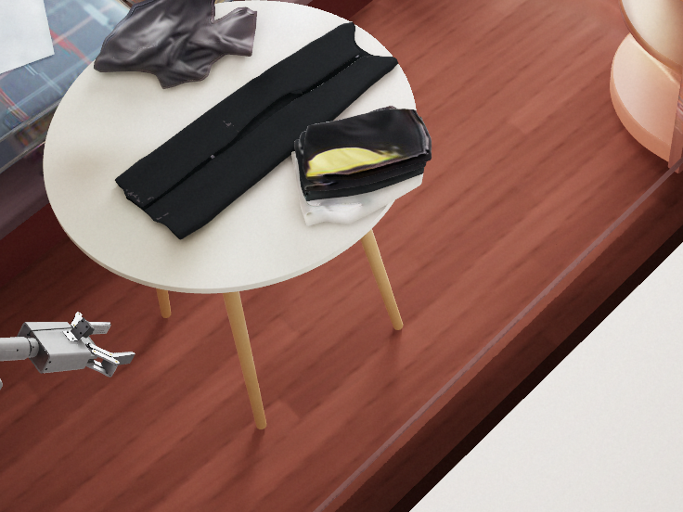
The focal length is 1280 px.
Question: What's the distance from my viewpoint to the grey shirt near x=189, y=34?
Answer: 2.88 m

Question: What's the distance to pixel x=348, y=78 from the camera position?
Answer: 2.78 m

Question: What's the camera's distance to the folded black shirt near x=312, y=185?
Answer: 2.54 m

